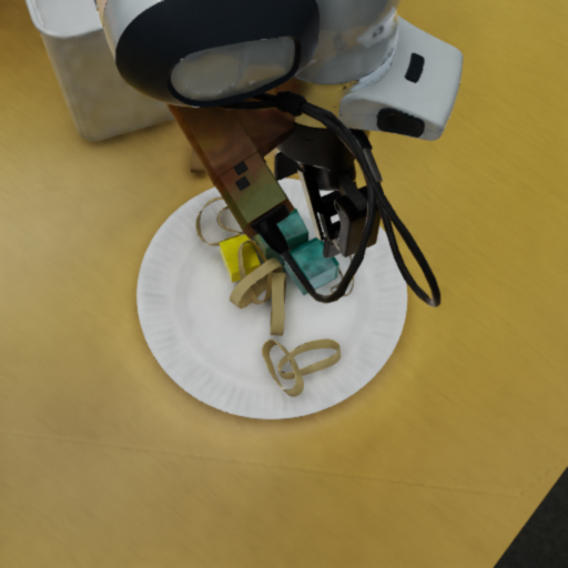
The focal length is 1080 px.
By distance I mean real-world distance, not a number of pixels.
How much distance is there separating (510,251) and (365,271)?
0.132 m

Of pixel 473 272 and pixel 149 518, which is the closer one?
pixel 149 518

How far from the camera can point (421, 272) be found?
928mm

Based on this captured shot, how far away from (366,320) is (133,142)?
0.275 m

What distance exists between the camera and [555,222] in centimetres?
95.3

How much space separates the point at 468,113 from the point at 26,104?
41.2 centimetres

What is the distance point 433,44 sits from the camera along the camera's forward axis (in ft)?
2.253

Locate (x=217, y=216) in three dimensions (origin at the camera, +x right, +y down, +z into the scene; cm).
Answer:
(-5.7, -5.8, 92.4)

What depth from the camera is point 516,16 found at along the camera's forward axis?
106.1 centimetres

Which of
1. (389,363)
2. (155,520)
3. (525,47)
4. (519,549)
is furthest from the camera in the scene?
(519,549)

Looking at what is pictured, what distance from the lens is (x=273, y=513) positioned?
83.0 centimetres

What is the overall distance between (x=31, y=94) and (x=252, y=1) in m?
0.500

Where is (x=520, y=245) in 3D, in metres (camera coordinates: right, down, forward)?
(0.207, -0.033, 0.942)

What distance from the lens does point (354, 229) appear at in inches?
29.60

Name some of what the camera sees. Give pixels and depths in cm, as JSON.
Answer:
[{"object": "thick rubber band", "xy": [241, 303], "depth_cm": 90.5}, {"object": "yellow block", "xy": [230, 251], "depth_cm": 91.1}]

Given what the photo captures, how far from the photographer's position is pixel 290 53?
588 millimetres

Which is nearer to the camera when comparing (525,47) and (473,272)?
(473,272)

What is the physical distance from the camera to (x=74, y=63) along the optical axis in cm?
87.0
